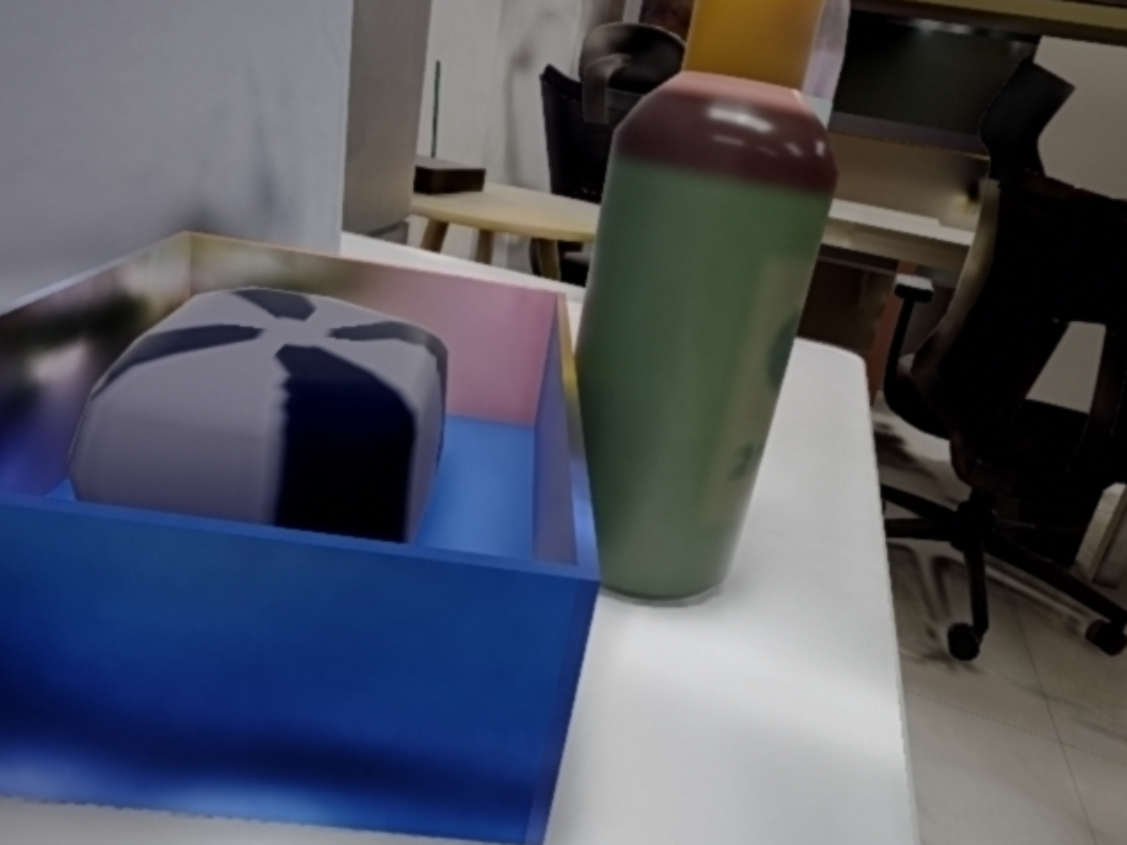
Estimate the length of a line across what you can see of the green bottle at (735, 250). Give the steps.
Actual size ≈ 4.9 cm
Opposite edges: (596, 225), (814, 264)
Apparent size = sqrt((814 - 596)^2 + (264 - 225)^2) = 221 px
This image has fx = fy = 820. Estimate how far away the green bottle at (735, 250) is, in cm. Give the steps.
Distance from the camera = focal length * actual size / apparent size = 820 * 4.9 / 221 = 18.2 cm
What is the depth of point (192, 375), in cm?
15.8
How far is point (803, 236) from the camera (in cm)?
17.4
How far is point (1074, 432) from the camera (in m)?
1.551
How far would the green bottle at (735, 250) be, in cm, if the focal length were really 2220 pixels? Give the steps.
Distance from the camera = focal length * actual size / apparent size = 2220 * 4.9 / 221 = 49.2 cm
